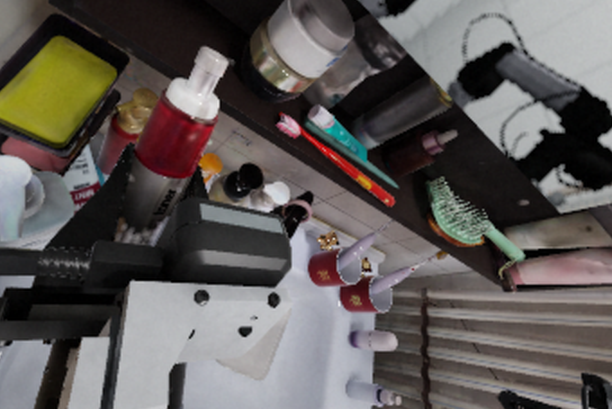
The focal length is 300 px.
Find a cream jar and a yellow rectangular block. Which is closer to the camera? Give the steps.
Cream jar: pixel (288, 51), depth ≈ 25.6 cm
Yellow rectangular block: pixel (71, 78), depth ≈ 30.5 cm
Comparison: 25.6 < 30.5
Answer: cream jar
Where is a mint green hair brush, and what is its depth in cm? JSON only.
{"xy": [463, 231], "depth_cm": 44.5}
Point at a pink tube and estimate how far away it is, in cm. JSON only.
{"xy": [533, 271], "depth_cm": 49.6}
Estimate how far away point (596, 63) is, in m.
0.19
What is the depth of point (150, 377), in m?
0.06
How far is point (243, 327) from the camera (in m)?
0.10
